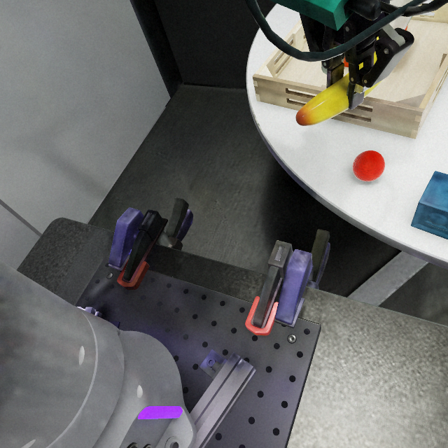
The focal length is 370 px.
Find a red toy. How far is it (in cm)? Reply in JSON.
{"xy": [362, 165], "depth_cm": 50.2}
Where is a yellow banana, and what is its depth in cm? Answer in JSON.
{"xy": [323, 106], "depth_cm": 43.1}
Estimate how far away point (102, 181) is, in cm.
164.7
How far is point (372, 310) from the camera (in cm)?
40.5
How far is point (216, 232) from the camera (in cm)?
144.5
